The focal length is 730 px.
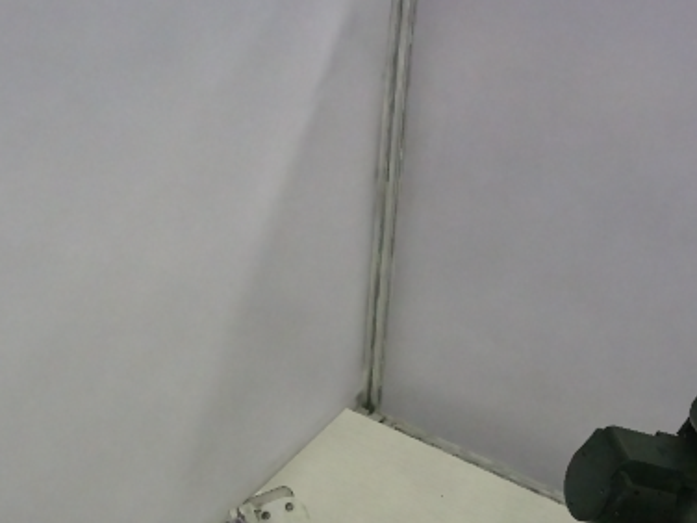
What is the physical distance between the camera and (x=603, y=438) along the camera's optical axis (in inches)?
20.52

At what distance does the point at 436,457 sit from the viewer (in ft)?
3.960

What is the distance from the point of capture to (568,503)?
537 millimetres

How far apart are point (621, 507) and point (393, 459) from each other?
0.725 metres

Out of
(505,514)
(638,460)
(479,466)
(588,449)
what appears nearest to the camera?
(638,460)

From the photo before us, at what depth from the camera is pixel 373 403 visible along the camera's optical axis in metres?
1.338

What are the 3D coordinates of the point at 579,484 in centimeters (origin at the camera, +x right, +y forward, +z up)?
(17.1, 53.1, -16.5)

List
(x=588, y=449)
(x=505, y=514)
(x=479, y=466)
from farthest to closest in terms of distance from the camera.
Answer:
(x=479, y=466) → (x=505, y=514) → (x=588, y=449)

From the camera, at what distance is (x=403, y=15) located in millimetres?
1029

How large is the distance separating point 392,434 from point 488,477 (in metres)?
0.180

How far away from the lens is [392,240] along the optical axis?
120.6cm

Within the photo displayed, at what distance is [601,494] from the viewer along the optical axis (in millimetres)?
503

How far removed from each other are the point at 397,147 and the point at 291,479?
547 millimetres

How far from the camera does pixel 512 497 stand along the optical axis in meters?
1.133

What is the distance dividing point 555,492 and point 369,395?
1.200ft

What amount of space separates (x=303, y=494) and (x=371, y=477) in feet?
0.380

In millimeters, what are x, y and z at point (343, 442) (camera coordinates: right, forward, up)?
(-8, 1229, -309)

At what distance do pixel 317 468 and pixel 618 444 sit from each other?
73.6 centimetres

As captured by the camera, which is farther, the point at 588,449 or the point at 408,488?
the point at 408,488

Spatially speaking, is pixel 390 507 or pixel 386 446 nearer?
pixel 390 507

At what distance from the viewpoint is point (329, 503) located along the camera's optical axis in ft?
3.625

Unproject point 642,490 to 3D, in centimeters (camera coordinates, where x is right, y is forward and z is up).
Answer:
(20.7, 50.4, -16.1)

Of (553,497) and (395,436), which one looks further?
(395,436)
